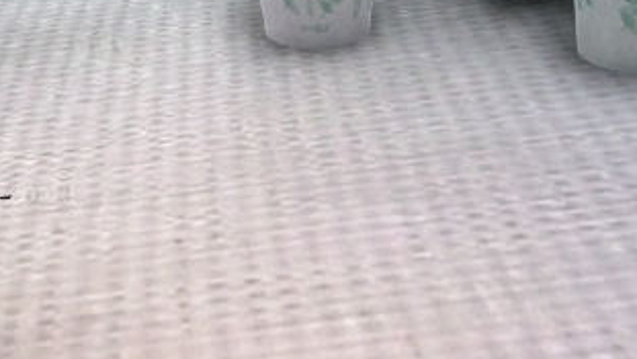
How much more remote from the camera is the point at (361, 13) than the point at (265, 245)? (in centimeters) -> 14.1 cm
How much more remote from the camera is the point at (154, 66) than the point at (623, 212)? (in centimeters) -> 12.6 cm
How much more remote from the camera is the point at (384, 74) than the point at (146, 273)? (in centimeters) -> 12.6 cm
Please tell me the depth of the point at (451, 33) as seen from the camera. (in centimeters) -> 56.4 cm
